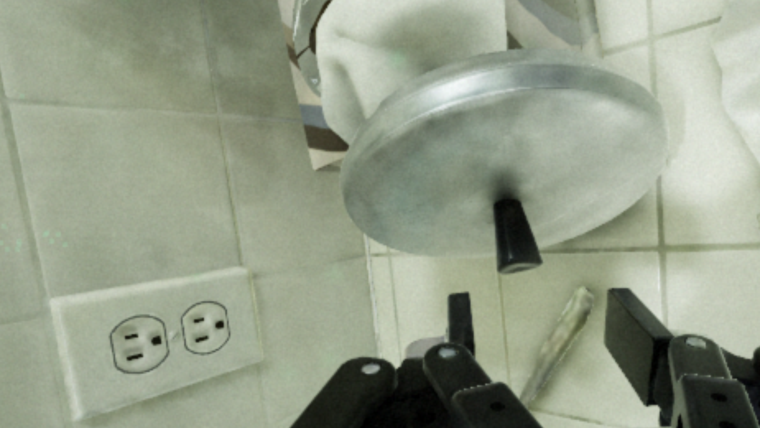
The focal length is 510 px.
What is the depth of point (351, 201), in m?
0.232
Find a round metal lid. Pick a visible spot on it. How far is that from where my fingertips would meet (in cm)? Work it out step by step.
Where the fingertips would meet: at (536, 313), depth ≈ 17.4 cm
Round metal lid: at (502, 190), depth ≈ 23.0 cm
Forward = object depth - fingertip depth = 23.0 - 17.4 = 5.6 cm
Right of the fingertips ≈ -0.6 cm
Down from the fingertips ≈ -5.1 cm
Straight-line distance = √(forward² + right² + down²) = √(5.6² + (-0.6)² + (-5.1)²) = 7.6 cm
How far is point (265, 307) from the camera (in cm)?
36.6
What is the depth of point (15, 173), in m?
0.260
